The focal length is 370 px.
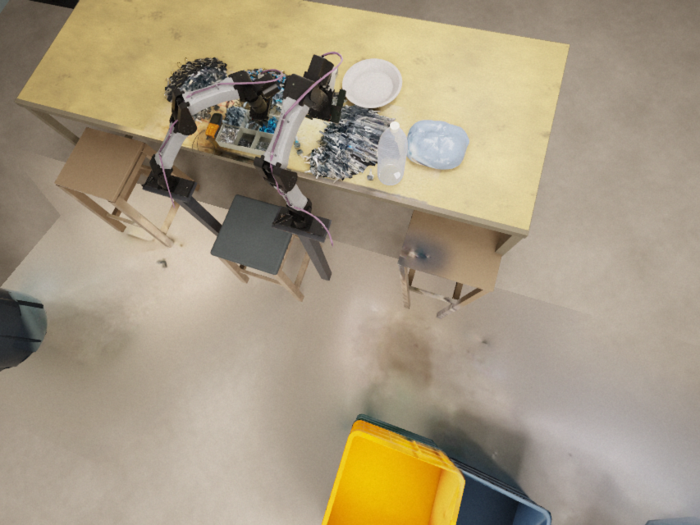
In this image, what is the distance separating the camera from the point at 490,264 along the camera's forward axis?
1647mm

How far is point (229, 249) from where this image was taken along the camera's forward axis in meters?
1.765

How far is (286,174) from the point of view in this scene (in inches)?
41.13

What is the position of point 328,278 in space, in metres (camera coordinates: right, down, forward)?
(-0.132, 0.098, 2.235)

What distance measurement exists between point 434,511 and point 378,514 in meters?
0.247

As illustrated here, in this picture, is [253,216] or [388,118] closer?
[388,118]

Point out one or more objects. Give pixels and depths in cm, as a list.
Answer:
- grey compartment box [243, 134]: 160.3 cm
- water bottle [391, 148]: 125.2 cm
- white dish [368, 89]: 162.8 cm
- wooden stool [438, 251]: 167.8 cm

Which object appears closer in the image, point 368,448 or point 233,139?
point 233,139

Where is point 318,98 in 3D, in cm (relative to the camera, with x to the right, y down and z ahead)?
(-8.8, -45.8, 101.9)

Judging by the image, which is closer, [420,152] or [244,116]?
[420,152]

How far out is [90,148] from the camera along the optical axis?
6.427ft

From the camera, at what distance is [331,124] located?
61.62 inches

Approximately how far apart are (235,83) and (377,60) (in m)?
0.708

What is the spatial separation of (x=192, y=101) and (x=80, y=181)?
3.750 ft

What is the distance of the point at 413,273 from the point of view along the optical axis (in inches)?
80.30

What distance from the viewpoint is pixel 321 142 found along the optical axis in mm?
1558

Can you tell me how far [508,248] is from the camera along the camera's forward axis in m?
1.581

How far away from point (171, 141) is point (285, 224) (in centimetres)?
51.5
